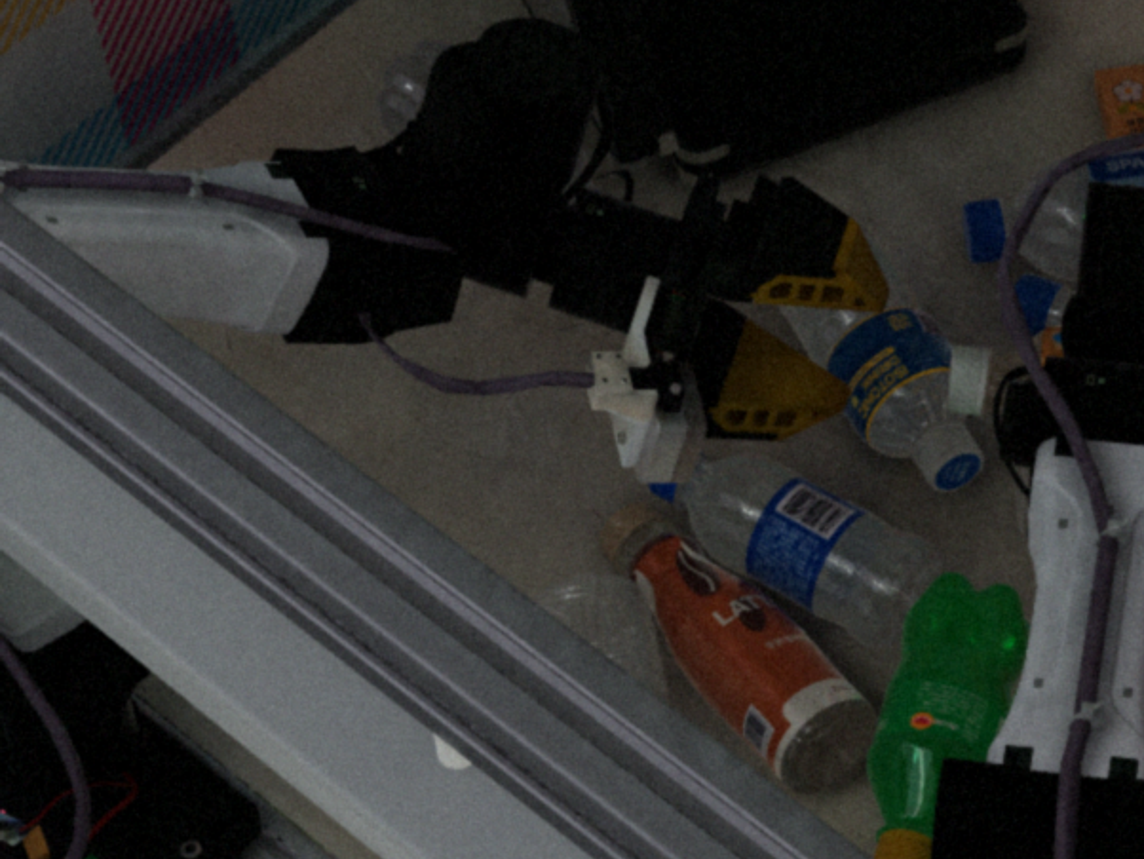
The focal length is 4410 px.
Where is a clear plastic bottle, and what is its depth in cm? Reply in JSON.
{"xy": [840, 576], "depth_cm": 215.2}
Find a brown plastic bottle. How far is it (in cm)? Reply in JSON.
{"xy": [698, 605], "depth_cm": 214.3}
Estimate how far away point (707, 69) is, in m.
2.398
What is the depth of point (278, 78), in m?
2.415
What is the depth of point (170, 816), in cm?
213.6
